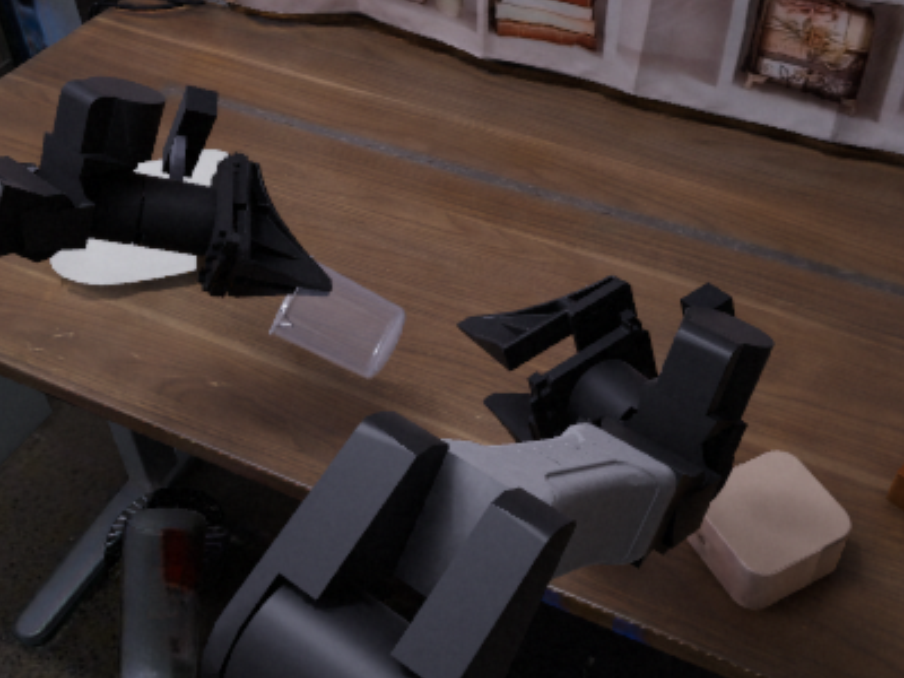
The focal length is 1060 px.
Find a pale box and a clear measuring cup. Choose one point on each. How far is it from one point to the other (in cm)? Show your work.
Pale box: pixel (789, 541), depth ≈ 82.7 cm
Clear measuring cup: pixel (344, 326), depth ≈ 87.1 cm
Offset across the image ≈ 39.1 cm
Depth offset = 87.1 - 82.7 = 4.4 cm
Distance = √(offset across the image² + depth offset²) = √(39.1² + 4.4²) = 39.3 cm
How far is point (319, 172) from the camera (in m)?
1.25
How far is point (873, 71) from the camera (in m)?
1.21
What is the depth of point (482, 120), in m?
1.34
